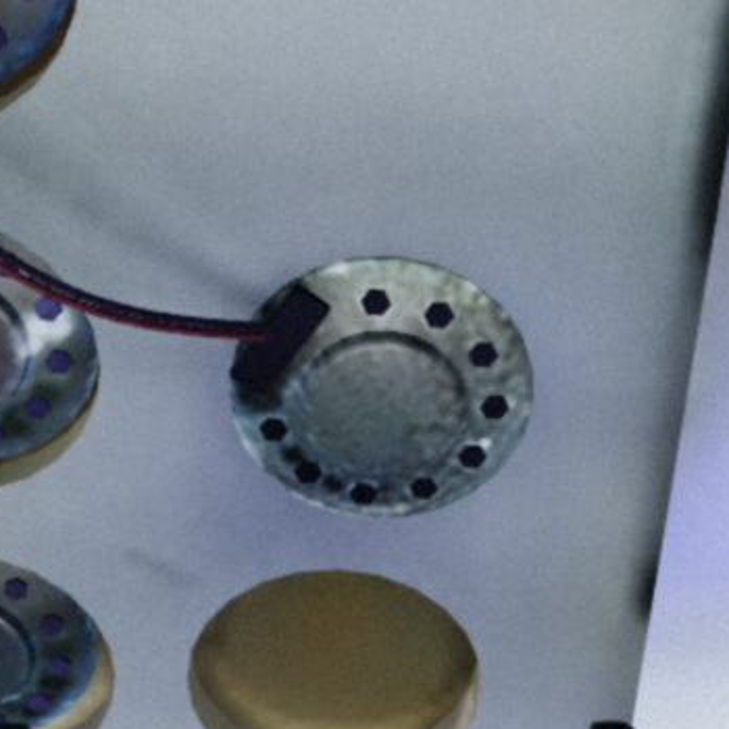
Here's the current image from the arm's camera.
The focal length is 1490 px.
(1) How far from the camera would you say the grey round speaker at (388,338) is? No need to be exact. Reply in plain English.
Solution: Its depth is about 14 cm.
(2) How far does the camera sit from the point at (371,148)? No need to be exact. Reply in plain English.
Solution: Somewhere near 14 cm.
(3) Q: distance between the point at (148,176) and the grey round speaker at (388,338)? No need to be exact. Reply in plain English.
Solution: Approximately 3 cm.
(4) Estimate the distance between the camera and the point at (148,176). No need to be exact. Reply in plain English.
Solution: 14 cm.
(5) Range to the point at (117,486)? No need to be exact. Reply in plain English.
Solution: Its depth is about 16 cm.
